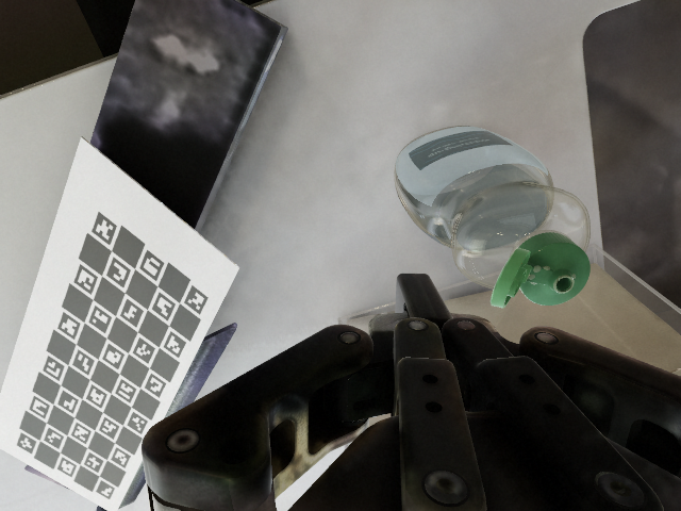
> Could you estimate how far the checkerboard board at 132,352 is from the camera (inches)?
About 14.7in from the camera.
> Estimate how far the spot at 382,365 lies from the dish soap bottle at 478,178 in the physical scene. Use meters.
It's about 0.176m.
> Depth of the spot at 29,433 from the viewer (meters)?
0.408m, roughly.
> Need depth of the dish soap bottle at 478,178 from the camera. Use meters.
That's 0.267m.
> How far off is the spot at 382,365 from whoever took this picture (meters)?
Somewhere near 0.119m.
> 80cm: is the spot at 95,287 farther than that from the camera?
No.
